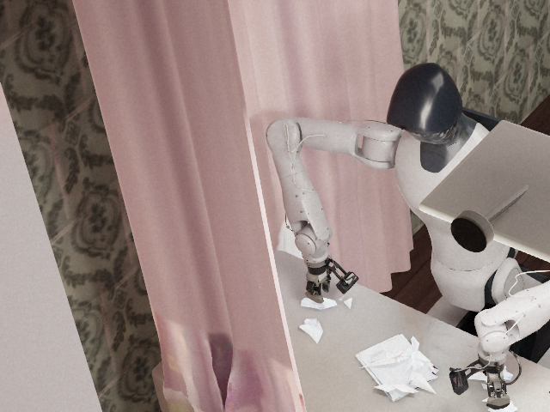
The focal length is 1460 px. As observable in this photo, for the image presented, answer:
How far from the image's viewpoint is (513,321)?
377.7 cm

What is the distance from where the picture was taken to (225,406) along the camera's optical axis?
3974 mm

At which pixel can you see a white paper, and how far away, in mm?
[387,354], 4269 mm

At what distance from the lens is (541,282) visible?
15.394ft

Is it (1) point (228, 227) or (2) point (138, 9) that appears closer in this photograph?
(2) point (138, 9)

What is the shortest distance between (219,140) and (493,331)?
913mm

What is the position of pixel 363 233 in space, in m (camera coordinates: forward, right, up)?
(5.331, 0.323, -0.102)

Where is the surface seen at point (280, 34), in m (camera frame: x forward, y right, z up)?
(4.485, 0.017, 0.528)

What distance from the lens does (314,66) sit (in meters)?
4.62

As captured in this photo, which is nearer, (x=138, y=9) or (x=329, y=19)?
(x=138, y=9)

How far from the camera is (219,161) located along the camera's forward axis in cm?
342.9

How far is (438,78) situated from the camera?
3818 mm

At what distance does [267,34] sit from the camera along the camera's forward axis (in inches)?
171.85

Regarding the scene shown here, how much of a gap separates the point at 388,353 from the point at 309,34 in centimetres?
102.7

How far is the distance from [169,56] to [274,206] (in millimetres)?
1451

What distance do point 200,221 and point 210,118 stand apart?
0.40 m

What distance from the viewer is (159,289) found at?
3976mm

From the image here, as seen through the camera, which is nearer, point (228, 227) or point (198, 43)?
point (198, 43)
